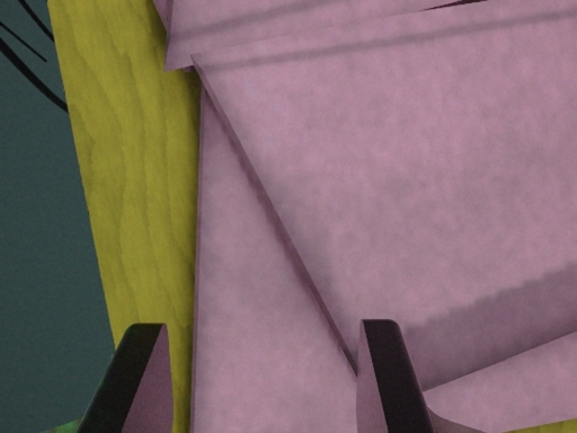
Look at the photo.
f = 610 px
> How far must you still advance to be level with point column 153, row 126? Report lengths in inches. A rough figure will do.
Around 2in to go.
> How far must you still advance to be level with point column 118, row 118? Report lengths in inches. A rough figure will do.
Around 2in to go.
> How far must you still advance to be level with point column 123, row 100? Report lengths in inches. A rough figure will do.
Around 2in to go.
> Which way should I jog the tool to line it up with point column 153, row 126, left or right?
For point column 153, row 126, it's left.
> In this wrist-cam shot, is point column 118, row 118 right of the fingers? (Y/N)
N
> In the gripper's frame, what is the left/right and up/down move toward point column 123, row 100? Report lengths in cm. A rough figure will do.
Move 3cm to the left and 4cm up.
